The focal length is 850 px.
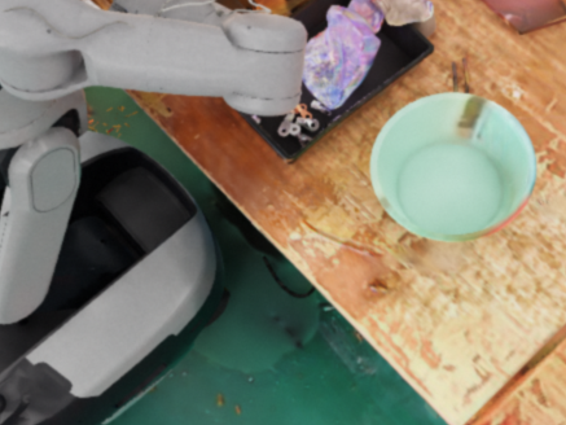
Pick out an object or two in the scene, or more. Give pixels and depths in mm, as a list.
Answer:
- pale green basin (473, 154): 1517 mm
- dark brown board (540, 5): 1615 mm

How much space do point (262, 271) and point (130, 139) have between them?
56.5cm

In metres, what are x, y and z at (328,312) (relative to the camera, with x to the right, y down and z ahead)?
(0.116, 0.257, 2.171)

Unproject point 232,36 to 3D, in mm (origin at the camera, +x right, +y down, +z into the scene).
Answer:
(-61, -213, 1029)

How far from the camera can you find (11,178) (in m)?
1.48

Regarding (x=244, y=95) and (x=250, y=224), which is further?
(x=250, y=224)

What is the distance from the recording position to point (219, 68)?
1.02 metres

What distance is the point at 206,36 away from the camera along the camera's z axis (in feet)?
3.35

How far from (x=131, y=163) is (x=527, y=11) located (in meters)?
1.01

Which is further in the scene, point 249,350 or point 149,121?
point 149,121

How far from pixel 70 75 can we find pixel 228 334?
1.22 metres

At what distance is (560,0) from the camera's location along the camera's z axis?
5.299 ft

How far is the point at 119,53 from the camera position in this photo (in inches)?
39.88

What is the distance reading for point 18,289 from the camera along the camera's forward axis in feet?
5.56

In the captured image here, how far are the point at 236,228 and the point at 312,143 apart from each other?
0.83 metres

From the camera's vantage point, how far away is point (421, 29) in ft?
5.24

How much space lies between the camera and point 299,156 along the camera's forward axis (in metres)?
1.50

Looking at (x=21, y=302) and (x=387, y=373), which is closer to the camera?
(x=21, y=302)
